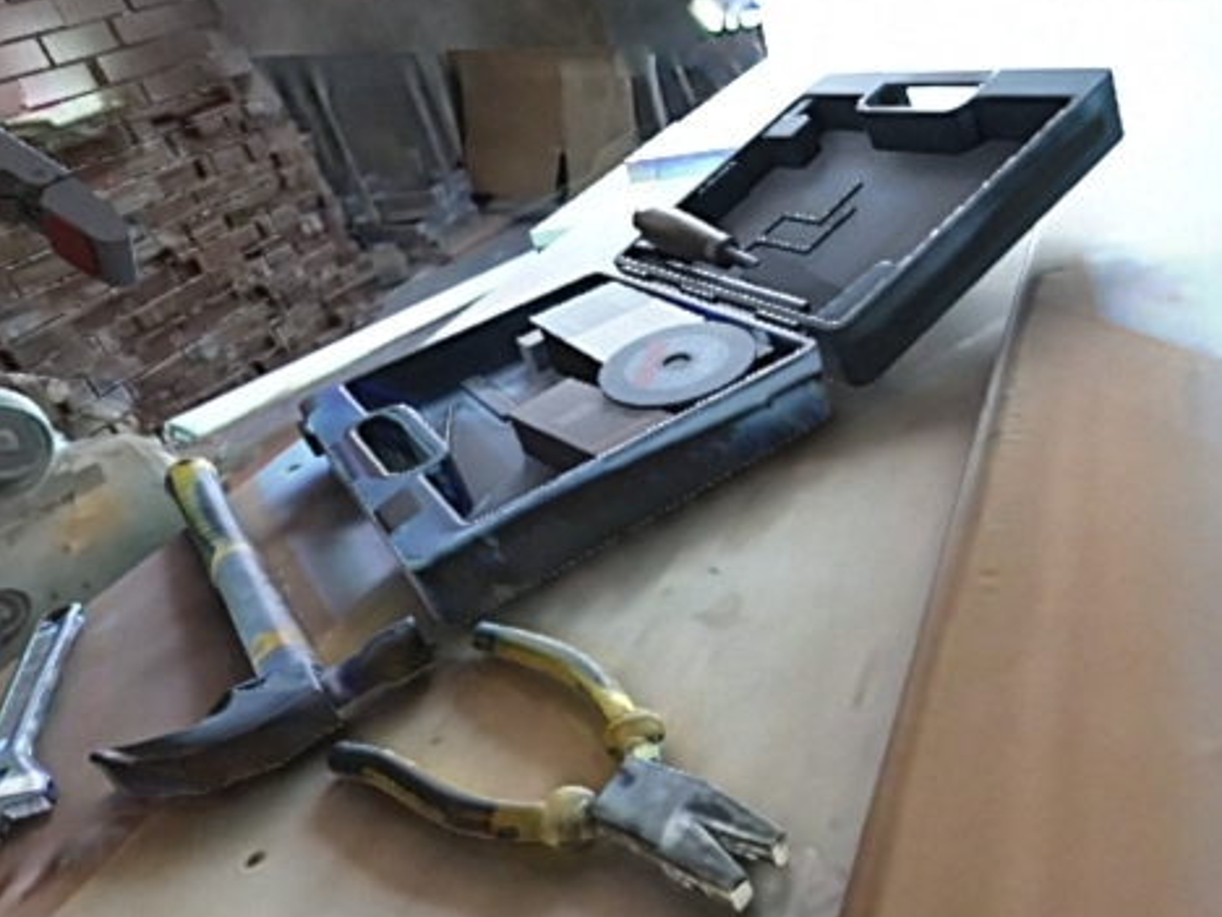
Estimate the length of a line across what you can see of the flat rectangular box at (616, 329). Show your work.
Physical size ≈ 8.9 cm
Edges: (551, 359), (671, 305)
Size in pixels = sqrt((671 - 551)^2 + (359 - 305)^2) = 132 px
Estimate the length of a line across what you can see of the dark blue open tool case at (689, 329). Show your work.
Physical size ≈ 46.4 cm
Edges: (376, 527), (1109, 67)
Size in pixels = sqrt((1109 - 376)^2 + (527 - 67)^2) = 865 px
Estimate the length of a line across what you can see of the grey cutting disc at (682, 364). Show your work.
Physical size ≈ 8.7 cm
Edges: (600, 385), (757, 346)
Size in pixels = sqrt((757 - 600)^2 + (385 - 346)^2) = 162 px
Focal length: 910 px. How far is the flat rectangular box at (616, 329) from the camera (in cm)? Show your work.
Distance = focal length * physical size / size in pixels = 910 * 8.9 / 132 = 61.4 cm
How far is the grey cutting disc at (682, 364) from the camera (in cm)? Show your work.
Distance = focal length * physical size / size in pixels = 910 * 8.7 / 162 = 48.9 cm
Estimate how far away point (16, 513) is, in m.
1.575
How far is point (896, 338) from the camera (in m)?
0.484
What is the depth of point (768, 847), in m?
0.264
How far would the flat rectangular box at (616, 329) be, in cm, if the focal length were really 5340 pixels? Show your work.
Distance = focal length * physical size / size in pixels = 5340 * 8.9 / 132 = 360.0 cm
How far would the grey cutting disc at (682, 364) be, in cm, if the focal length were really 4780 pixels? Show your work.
Distance = focal length * physical size / size in pixels = 4780 * 8.7 / 162 = 256.7 cm
